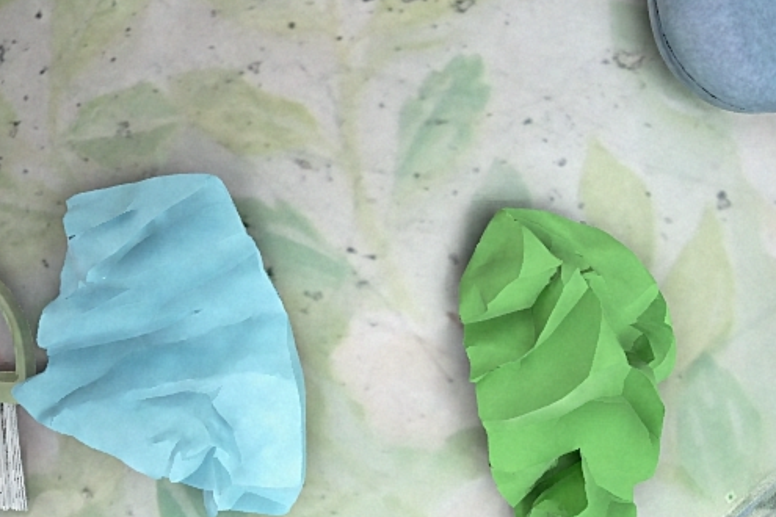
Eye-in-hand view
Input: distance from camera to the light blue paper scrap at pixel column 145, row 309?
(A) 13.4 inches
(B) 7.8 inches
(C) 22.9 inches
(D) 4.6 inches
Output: B
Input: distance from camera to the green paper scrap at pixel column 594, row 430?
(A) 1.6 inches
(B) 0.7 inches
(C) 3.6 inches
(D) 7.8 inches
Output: D
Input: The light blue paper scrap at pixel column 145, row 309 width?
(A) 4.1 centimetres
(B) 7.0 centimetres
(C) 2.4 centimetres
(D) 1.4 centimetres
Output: B
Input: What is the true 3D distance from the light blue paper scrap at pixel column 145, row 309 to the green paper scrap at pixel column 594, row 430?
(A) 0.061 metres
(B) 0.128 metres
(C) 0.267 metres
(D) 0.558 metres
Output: B
